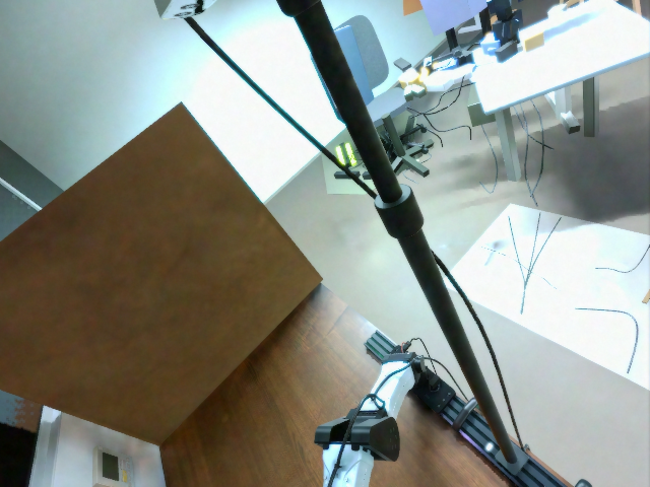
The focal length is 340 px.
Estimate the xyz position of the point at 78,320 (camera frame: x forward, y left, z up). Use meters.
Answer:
(0.900, 0.658, -0.205)

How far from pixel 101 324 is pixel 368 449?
32.32 inches

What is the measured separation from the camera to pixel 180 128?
0.879 m

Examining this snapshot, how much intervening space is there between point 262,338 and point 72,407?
1.928ft

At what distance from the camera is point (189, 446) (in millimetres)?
1114

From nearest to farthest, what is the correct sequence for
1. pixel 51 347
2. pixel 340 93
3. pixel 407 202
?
pixel 340 93 < pixel 407 202 < pixel 51 347

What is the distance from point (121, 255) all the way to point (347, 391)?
28.82 inches

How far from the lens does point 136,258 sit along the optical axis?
928 mm

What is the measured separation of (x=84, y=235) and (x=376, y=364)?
33.48 inches

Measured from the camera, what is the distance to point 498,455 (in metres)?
0.688

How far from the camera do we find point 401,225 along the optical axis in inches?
10.83

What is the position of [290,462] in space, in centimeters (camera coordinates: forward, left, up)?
(91.5, 9.2, -59.4)

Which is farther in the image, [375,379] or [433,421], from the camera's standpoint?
[375,379]

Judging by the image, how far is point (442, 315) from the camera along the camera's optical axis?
35.9 cm

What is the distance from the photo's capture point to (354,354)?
1043mm

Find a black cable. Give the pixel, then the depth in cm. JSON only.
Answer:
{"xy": [221, 53], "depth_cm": 25.8}

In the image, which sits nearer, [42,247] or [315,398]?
[42,247]

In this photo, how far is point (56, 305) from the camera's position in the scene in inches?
33.85
